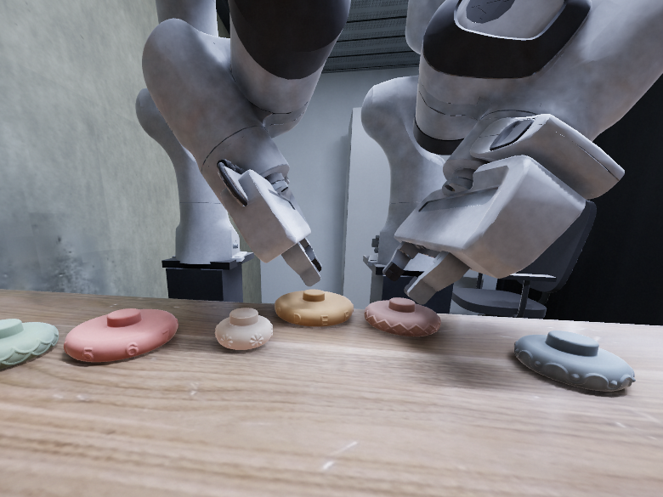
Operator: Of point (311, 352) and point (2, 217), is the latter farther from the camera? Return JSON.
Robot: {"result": true}
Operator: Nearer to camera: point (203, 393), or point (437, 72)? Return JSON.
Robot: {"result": "point (203, 393)"}
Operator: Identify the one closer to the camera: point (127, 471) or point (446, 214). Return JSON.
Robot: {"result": "point (127, 471)"}
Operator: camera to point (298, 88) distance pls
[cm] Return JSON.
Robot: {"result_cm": 27.3}
